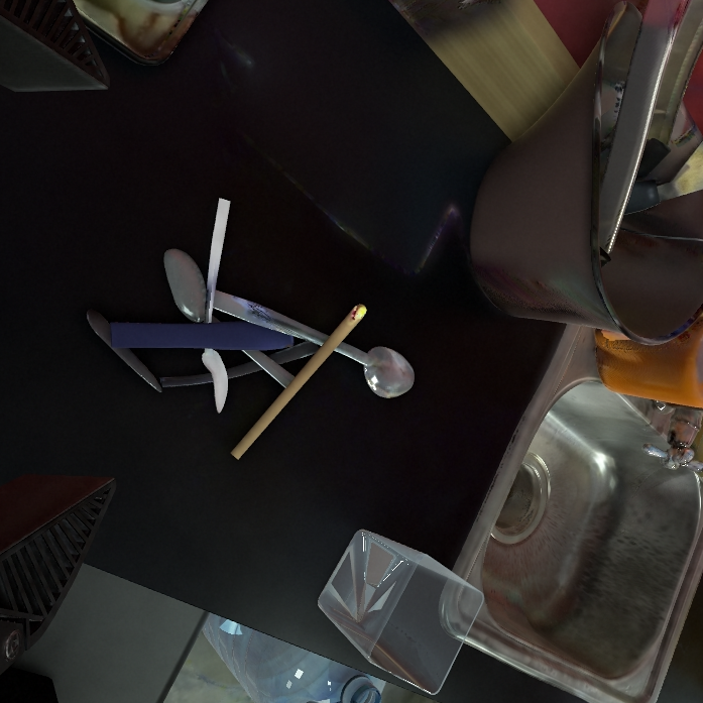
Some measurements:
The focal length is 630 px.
**Depth estimate for the white utensil @ <208, 316>, please.**
~40.9 cm

**is the dark blue utensil @ <123, 338> nearer to camera compared to the thin wooden rod @ <338, 333>
Yes or no?**
yes

**Tell me if the clear box @ <433, 622> is beyond 20 cm from the camera. Yes or no?**
yes

**Compare the depth of the metal spoon @ <393, 382> and the spot at pixel <664, 666>. Which is farther?**
the spot at pixel <664, 666>

**Can you tell me whether the spot at pixel <363, 356> or the spot at pixel <546, 449> is closer to the camera?**
the spot at pixel <363, 356>

**The spot at pixel <81, 534> and the spot at pixel <250, 353>: which is further from the camera?**
the spot at pixel <250, 353>

**Please estimate how far the dark blue utensil @ <123, 338> lies from the metal spoon @ <393, 382>.**
~20.3 cm

**What distance is the spot at pixel <144, 699> from the camera at?**
~111.2 cm

